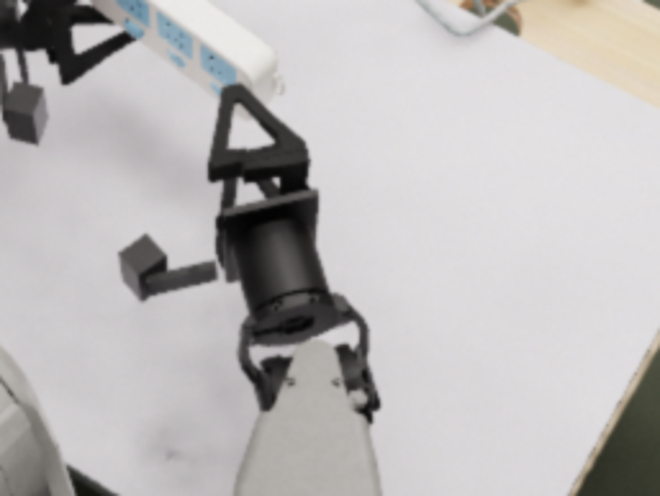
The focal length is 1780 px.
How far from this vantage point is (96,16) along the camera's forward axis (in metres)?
1.346

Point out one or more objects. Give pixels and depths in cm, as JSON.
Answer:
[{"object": "white power strip", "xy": [201, 32], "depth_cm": 125.8}]

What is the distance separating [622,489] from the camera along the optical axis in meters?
2.006

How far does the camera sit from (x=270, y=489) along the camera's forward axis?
1071 mm

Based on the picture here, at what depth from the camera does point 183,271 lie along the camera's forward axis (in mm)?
1197

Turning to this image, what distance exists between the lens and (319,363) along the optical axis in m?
1.131

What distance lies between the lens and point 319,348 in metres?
1.138

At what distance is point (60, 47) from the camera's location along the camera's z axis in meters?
1.334
